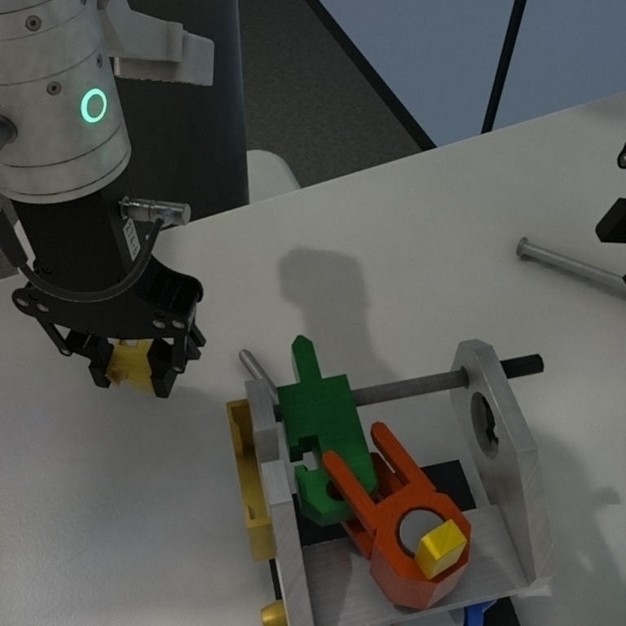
| sensor-to-yoke @ (407, 575) distance | 25.6 centimeters |
| distance from camera to point (621, 119) | 59.4 centimeters |
| the bar @ (412, 387) depth from viewpoint | 32.1 centimeters |
| spatial distance the piston @ (604, 275) to the yoke @ (407, 575) | 29.5 centimeters |
| farthest of point (116, 618) and the piston @ (604, 275) | the piston @ (604, 275) |
